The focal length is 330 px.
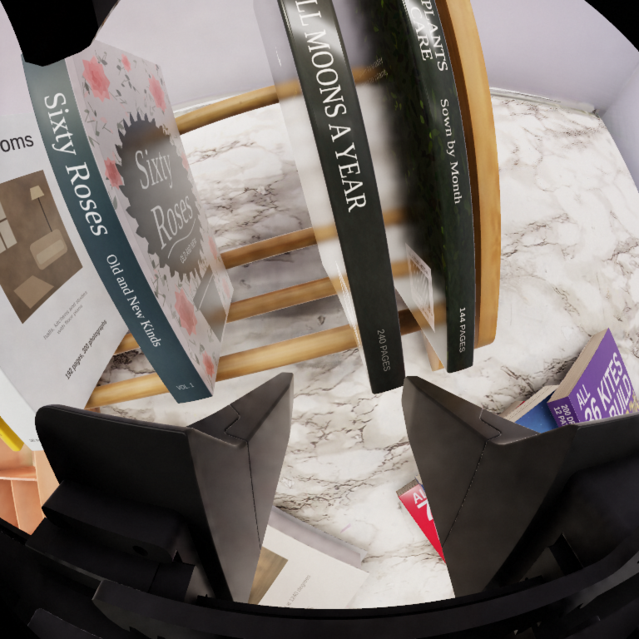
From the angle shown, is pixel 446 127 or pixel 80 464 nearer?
pixel 80 464

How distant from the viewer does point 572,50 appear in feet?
0.803

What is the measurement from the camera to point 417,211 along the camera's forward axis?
12.6cm

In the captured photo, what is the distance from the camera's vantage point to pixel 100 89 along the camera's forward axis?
3.97 inches

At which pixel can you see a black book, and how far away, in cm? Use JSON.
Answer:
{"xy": [342, 209], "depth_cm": 9.9}

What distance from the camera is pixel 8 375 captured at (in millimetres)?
122

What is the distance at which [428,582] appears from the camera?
228 mm

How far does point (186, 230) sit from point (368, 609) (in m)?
0.205

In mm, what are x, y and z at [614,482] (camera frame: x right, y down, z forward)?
(46, 26, 33)

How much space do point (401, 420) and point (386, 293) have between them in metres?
0.181

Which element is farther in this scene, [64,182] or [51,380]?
[51,380]

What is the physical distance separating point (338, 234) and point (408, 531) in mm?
264

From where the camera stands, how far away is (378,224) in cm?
10.3

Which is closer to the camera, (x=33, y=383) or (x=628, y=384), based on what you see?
(x=33, y=383)

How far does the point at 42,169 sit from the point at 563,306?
471 millimetres

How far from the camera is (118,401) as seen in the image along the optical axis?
0.198 m

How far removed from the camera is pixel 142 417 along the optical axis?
0.932ft

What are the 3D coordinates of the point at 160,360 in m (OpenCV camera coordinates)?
(-0.078, 0.020, 0.151)
